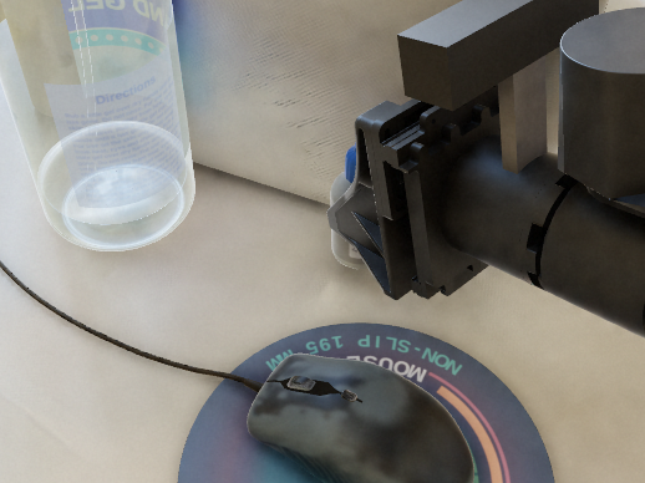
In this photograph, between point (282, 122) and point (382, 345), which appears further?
point (282, 122)

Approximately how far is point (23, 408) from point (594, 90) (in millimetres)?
338

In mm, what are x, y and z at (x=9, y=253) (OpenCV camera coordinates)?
(-195, 7, 521)

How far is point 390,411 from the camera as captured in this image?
0.406 m

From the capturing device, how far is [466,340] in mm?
485

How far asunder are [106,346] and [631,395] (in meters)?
0.300

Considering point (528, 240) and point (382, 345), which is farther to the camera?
point (382, 345)

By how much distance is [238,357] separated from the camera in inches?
18.64

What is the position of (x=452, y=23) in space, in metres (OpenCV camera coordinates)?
(0.048, -0.081, 0.307)

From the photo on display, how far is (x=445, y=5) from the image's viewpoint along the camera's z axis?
0.411m

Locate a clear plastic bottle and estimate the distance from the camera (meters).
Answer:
(91, 107), 0.430 meters

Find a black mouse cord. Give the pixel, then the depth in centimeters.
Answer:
[172,364], 46.6 centimeters

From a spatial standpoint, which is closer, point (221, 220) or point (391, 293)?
point (391, 293)

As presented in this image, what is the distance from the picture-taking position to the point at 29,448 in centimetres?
43.3

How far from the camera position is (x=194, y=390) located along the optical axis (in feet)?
1.505

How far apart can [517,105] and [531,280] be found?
0.075 metres

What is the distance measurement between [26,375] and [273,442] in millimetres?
148

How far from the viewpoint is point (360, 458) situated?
39.4 cm

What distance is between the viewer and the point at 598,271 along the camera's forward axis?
0.314m
